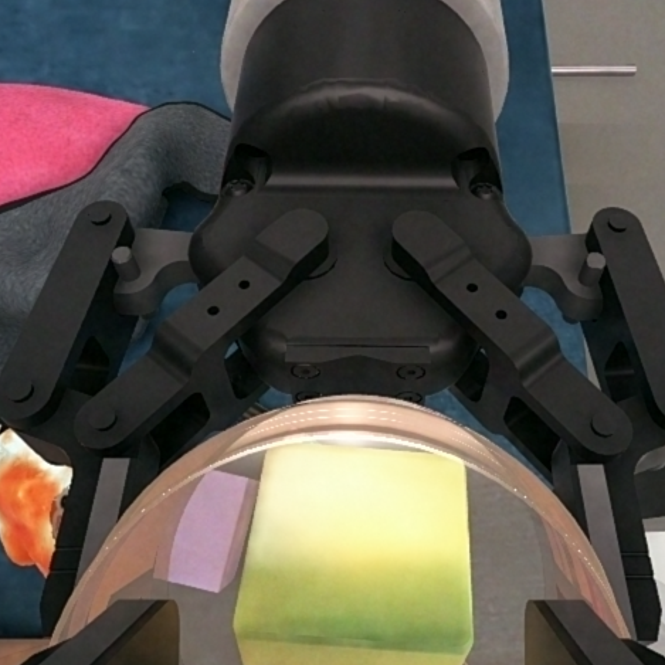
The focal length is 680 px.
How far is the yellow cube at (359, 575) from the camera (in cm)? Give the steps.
True size ≈ 3.5 cm
Edge pixels: (243, 567), (470, 584)
Apparent size = √((470 - 243)² + (584 - 567)²) = 228 px
Distance = focal length × true size / apparent size = 680 × 3.5 / 228 = 10.4 cm
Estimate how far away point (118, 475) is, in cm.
12.9
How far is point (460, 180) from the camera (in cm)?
17.3
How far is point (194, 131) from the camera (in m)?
0.394
